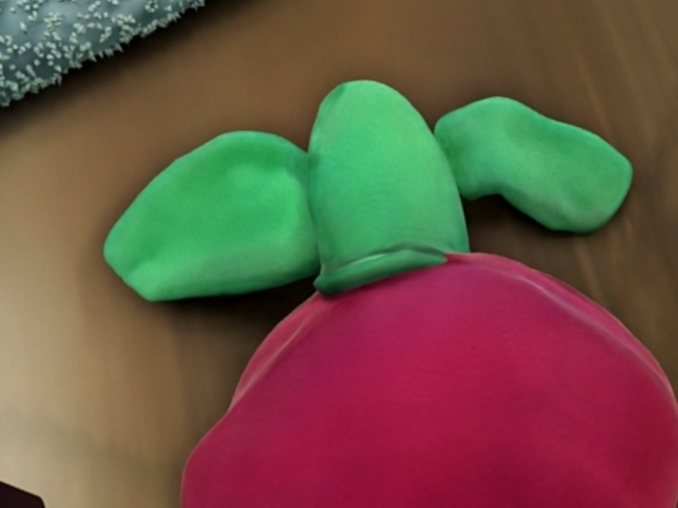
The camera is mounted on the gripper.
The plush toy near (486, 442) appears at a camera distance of 0.092 m.
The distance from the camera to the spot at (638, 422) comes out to 0.100 m.
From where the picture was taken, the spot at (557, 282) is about 0.120 m away.
